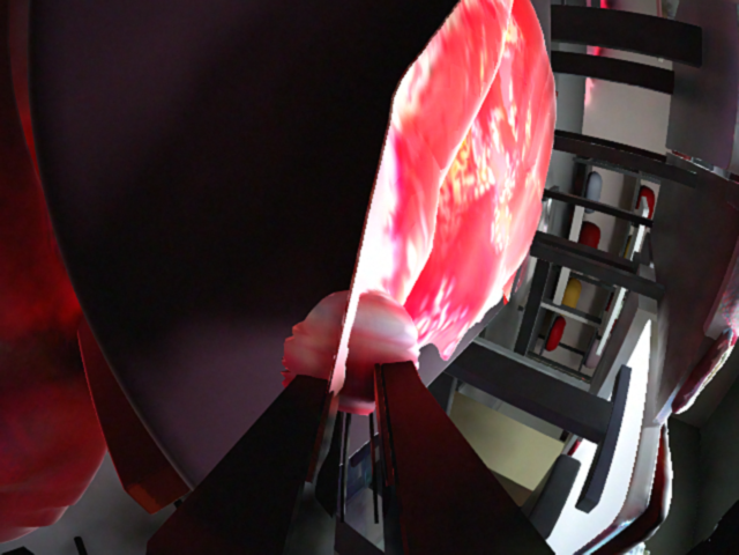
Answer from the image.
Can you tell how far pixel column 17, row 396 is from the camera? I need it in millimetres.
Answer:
164 mm
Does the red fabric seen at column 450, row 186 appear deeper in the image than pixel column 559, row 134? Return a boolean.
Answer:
false
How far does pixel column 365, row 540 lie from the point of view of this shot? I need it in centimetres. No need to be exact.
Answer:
37 cm
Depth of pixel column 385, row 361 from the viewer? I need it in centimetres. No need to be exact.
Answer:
8 cm
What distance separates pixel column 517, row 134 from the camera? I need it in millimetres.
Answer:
187 mm
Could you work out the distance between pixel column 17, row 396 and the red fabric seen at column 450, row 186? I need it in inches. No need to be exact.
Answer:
14 in
